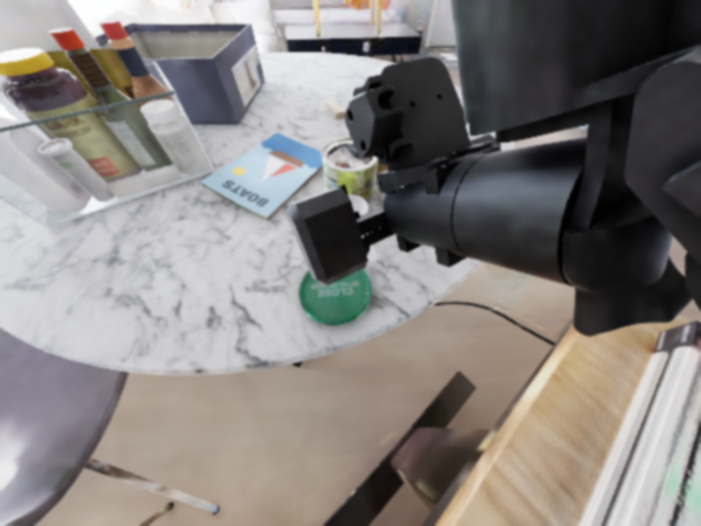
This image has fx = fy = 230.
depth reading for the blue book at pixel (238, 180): 39cm
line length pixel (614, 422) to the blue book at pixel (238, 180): 56cm
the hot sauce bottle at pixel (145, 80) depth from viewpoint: 35cm
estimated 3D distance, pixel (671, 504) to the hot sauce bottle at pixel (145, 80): 73cm
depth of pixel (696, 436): 20cm
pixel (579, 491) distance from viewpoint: 21cm
